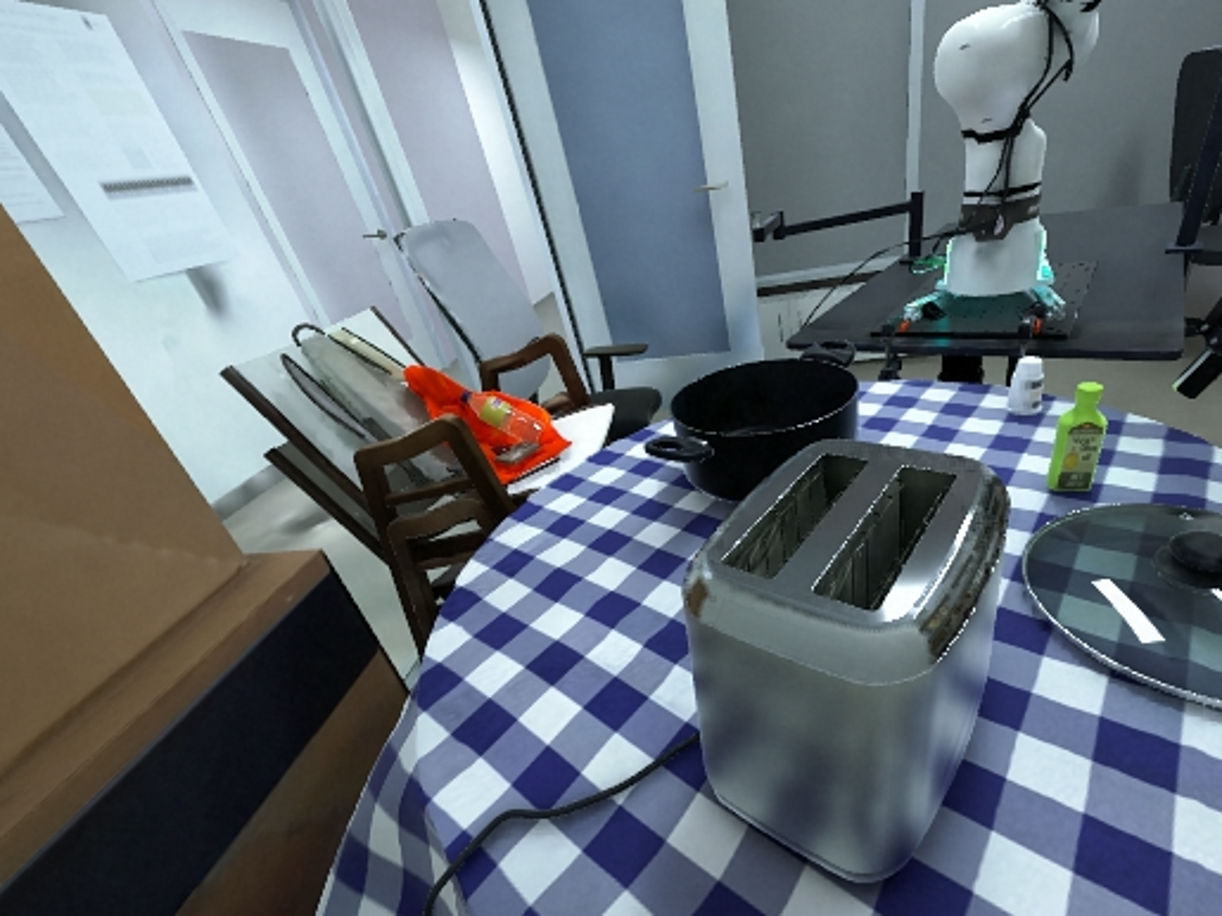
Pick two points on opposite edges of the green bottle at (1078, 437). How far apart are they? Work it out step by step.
True size ≈ 12.0 cm
Endpoints: (1065, 490), (1092, 382)
Size in pixels = √((1092 - 1065)² + (490 - 382)²) = 111 px
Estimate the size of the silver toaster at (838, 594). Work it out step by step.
True size ≈ 26.3 cm
Endpoints: (802, 853), (861, 441)
Size in pixels = √((861 - 802)² + (853 - 441)²) = 416 px
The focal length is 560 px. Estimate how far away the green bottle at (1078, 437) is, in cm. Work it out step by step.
Depth = focal length · true size / size in pixels = 560 · 12.0 / 111 = 60.5 cm
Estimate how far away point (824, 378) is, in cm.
79.3
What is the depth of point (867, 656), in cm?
25.6
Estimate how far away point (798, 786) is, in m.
0.315
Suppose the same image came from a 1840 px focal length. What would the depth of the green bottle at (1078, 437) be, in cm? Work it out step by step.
Depth = focal length · true size / size in pixels = 1840 · 12.0 / 111 = 198.9 cm
